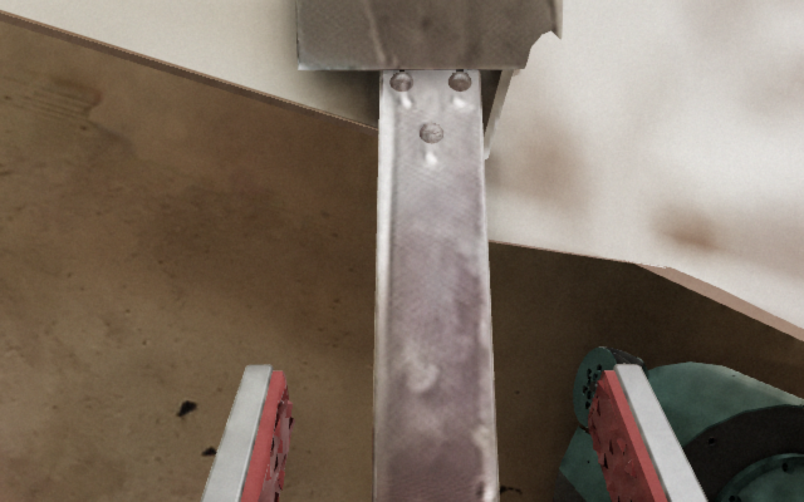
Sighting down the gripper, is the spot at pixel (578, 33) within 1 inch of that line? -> Nope
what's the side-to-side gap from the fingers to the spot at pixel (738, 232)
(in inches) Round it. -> 3 inches right to line up with the spot at pixel (738, 232).
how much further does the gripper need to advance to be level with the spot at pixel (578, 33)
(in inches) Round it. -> It's 3 inches.
